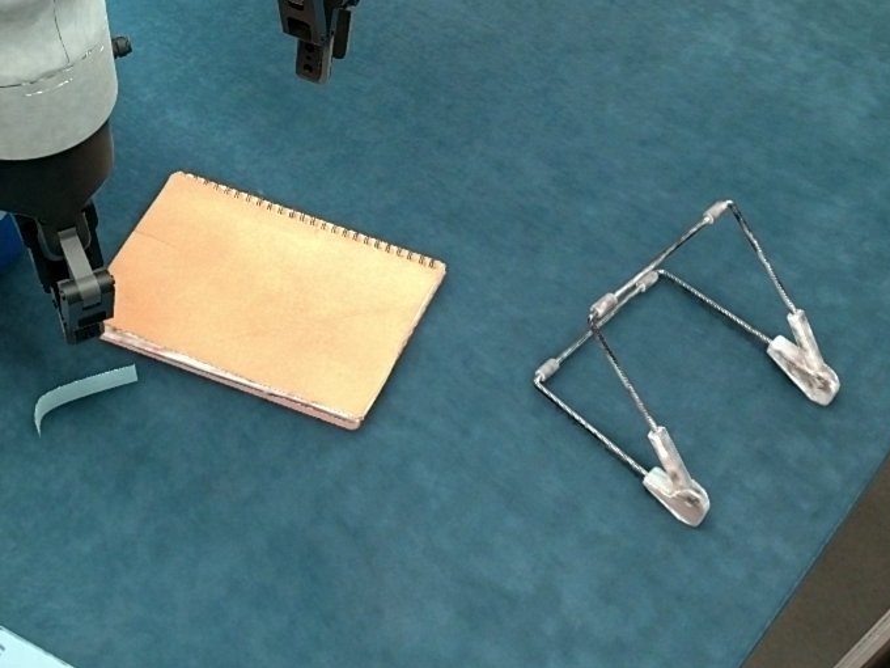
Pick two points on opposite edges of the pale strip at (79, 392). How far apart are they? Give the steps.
Real span ~ 6.8 cm
Edges: (35, 416), (133, 365)
Span in the image = sqrt((133 - 35)**2 + (416 - 365)**2) = 110 px
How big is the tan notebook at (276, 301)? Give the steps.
Real span ~ 20.8 cm
Edges: (123, 246), (403, 348)
Span in the image = sqrt((403 - 123)**2 + (348 - 246)**2) = 298 px
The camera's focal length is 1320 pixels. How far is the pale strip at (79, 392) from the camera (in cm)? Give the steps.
Distance = focal length * real span / span in the image = 1320 * 6.8 / 110 = 81.6 cm
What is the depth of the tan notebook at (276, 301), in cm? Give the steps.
Distance = focal length * real span / span in the image = 1320 * 20.8 / 298 = 92.1 cm
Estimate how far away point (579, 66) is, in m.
1.082
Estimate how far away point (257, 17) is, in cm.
106.5
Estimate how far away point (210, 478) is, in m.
0.842
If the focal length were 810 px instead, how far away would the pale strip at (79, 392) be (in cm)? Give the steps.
Distance = focal length * real span / span in the image = 810 * 6.8 / 110 = 50.1 cm
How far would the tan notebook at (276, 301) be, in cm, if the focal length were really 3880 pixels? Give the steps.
Distance = focal length * real span / span in the image = 3880 * 20.8 / 298 = 270.8 cm
